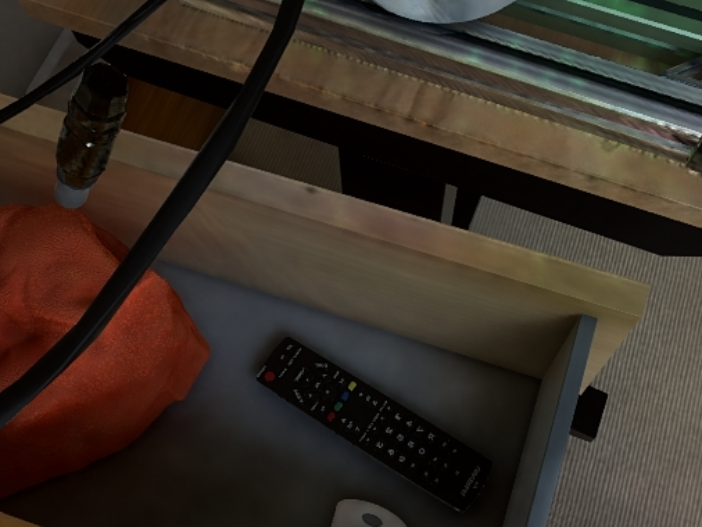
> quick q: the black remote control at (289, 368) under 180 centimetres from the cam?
Yes
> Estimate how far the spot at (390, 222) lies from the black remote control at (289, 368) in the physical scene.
19.0 centimetres
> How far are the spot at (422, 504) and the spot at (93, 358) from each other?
28.8 centimetres
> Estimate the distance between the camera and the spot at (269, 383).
72.8 centimetres
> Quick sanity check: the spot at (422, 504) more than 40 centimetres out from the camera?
Yes
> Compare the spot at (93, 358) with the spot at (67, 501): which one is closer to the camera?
The spot at (93, 358)
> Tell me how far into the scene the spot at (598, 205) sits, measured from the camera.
64.4 centimetres
